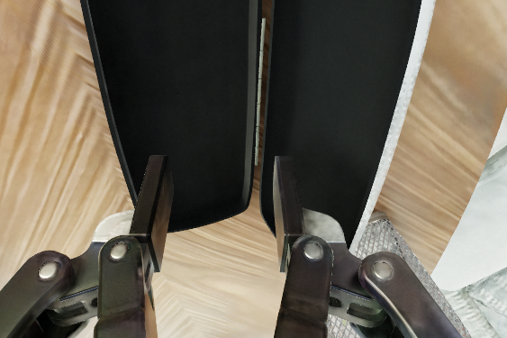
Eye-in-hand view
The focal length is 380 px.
Input: Forward distance along the gripper's axis, fingertips to point (259, 214)?
Options: 1.9 inches | 0.9 inches | 0.4 inches
Output: 1.9 inches
Input: Give the straight-line distance between the glasses case at (152, 41) and the tool tip.
Options: 2.3 inches | 1.3 inches | 4.1 inches
Output: 2.3 inches
Input: For alignment with point (259, 214), would you move the gripper left or right?
Options: left | right
Output: right
